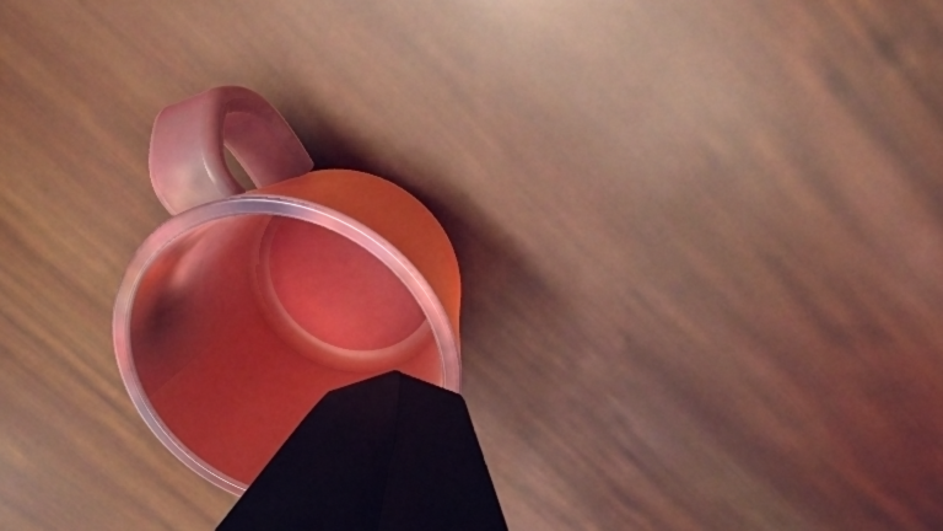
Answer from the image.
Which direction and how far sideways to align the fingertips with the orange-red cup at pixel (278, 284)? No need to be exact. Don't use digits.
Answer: left: three centimetres
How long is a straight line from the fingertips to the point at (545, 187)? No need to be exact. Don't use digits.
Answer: seven centimetres
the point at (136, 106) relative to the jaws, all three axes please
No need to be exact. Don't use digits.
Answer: left: six centimetres, then up: three centimetres, then forward: seven centimetres
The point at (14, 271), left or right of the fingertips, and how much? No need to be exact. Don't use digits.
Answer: left: ten centimetres
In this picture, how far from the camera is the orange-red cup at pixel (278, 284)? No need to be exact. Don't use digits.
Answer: sixteen centimetres
